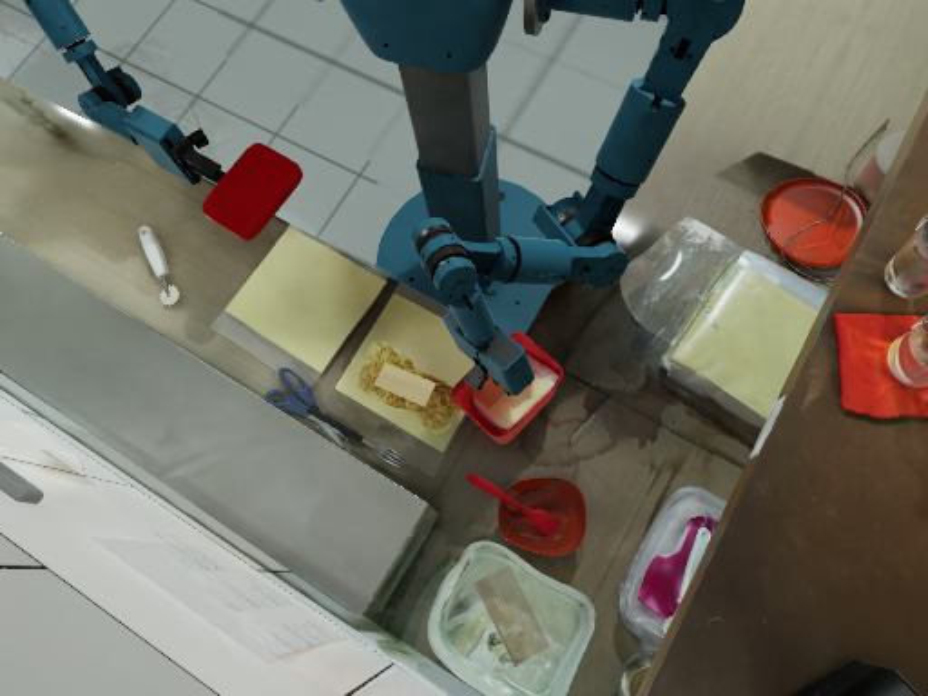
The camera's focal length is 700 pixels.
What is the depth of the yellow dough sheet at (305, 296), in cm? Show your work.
True size ~ 20.8 cm
Opposite edges: (275, 342), (335, 252)
Size in pixels = sqrt((335 - 275)**2 + (342 - 252)**2) = 108 px
Distance = focal length * true size / size in pixels = 700 * 20.8 / 108 = 134.8 cm
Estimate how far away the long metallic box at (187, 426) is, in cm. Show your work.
True size ~ 18.4 cm
Opposite edges: (155, 477), (221, 373)
Size in pixels = sqrt((221 - 155)**2 + (477 - 373)**2) = 123 px
Distance = focal length * true size / size in pixels = 700 * 18.4 / 123 = 104.7 cm
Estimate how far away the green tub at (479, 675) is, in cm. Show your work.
True size ~ 21.1 cm
Opposite edges: (438, 587), (576, 669)
Size in pixels = sqrt((576 - 438)**2 + (669 - 587)**2) = 161 px
Distance = focal length * true size / size in pixels = 700 * 21.1 / 161 = 91.7 cm
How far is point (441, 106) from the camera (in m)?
1.23
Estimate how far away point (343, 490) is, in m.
1.04
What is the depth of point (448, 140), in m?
1.33
